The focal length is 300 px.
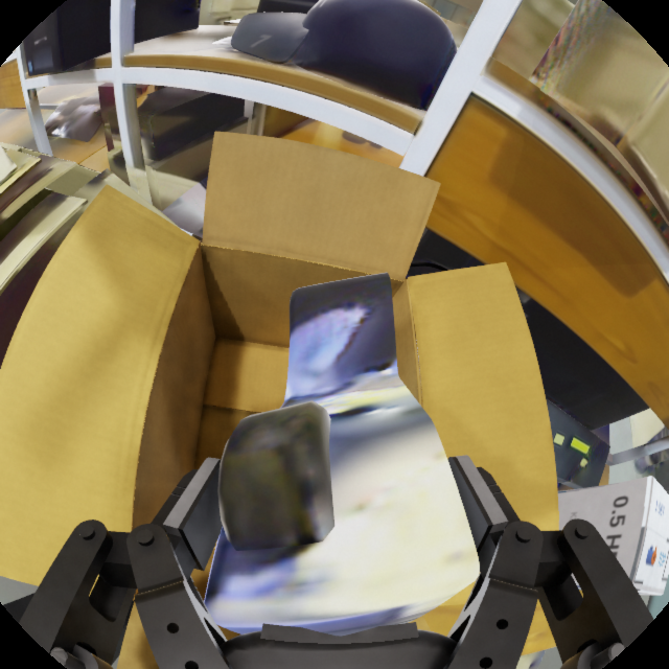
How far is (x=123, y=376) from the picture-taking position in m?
0.17

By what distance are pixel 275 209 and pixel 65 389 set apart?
22.3 centimetres

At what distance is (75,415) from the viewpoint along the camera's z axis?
0.13m

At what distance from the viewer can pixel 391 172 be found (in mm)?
234

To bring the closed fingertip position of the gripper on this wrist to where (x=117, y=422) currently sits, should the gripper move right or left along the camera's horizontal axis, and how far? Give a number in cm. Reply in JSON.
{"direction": "left", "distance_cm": 14.8}

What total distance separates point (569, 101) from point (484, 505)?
250mm

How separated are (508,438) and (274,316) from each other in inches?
11.69

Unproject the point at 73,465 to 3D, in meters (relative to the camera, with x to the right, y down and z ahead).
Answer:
(-0.164, 0.082, 0.121)

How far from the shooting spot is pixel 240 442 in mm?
93

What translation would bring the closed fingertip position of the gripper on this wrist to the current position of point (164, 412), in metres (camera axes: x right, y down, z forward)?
(-0.146, 0.014, 0.113)

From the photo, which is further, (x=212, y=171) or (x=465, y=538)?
(x=212, y=171)

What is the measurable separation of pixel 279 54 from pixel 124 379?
12.79 inches

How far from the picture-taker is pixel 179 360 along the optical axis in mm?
251

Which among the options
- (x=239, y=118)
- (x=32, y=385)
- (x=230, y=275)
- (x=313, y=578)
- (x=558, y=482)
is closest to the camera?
(x=313, y=578)

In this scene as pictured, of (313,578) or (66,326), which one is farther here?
(66,326)

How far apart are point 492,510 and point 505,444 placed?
0.528ft

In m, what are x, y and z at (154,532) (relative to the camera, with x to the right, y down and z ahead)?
(-0.047, 0.052, 0.055)

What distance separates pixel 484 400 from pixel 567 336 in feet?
0.95

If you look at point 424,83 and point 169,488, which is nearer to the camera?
point 424,83

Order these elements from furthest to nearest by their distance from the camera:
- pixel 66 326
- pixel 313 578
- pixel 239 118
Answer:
pixel 239 118, pixel 66 326, pixel 313 578

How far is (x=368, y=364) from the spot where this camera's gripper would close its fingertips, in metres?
0.10

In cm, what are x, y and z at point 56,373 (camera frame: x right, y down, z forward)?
(-17.9, 2.5, 13.0)

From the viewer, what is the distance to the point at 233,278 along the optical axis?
0.30 metres

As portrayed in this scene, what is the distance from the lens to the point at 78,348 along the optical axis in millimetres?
146

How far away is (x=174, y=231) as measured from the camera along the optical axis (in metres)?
0.23

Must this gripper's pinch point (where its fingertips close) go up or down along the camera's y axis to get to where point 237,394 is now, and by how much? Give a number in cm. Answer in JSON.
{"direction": "down", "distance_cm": 3.3}

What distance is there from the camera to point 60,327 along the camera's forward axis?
0.14 metres
